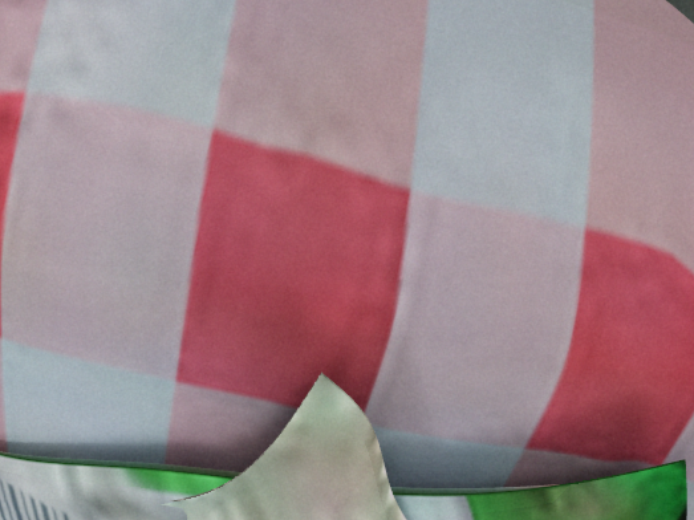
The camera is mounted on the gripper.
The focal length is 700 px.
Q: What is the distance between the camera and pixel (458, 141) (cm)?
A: 15 cm
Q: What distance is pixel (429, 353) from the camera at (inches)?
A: 6 in
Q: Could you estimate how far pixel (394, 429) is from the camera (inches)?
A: 6 in
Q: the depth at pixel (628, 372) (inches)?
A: 6 in
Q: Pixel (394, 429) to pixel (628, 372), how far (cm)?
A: 5 cm
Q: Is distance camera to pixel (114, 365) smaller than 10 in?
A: yes
